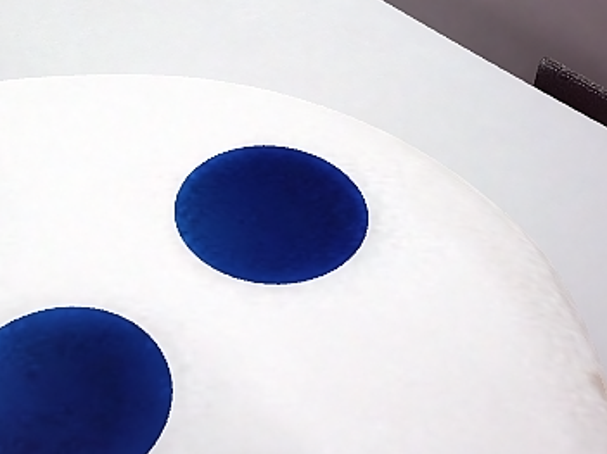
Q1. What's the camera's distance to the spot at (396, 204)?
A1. 0.088 meters

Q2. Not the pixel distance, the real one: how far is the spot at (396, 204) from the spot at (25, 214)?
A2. 0.031 meters

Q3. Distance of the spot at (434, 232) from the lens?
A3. 0.086 meters

